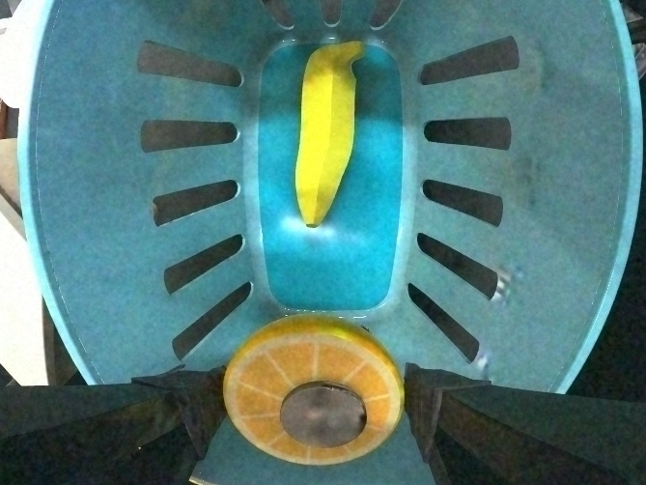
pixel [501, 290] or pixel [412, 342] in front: Pixel [501, 290].
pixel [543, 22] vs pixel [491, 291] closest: Pixel [543, 22].
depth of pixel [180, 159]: 12.6cm.
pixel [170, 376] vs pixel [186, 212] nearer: Pixel [170, 376].
